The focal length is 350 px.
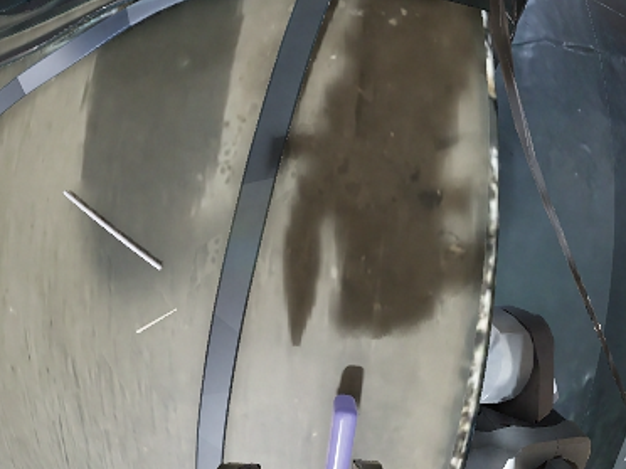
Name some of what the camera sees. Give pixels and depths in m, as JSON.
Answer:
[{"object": "black strap", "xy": [283, 69], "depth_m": 0.161}, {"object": "purple lighter", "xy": [349, 417], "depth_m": 0.143}]

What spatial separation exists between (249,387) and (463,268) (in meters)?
0.125

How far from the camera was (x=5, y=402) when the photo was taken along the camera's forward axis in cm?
17.2

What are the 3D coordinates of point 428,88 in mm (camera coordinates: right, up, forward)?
(60, 79, 172)

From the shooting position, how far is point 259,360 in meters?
0.168

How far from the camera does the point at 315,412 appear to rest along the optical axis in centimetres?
16.6

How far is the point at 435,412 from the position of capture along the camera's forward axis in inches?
6.45

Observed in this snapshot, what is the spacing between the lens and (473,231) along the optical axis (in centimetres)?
16.8

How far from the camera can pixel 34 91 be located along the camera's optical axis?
0.181 m

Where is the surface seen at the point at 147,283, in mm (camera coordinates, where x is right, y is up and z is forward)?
(-88, -24, 172)

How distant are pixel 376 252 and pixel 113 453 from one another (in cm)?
20.2

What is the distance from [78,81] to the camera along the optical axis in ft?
0.589

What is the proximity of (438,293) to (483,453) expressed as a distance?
0.181m

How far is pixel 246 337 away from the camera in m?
0.169

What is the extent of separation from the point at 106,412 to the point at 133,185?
0.443 feet
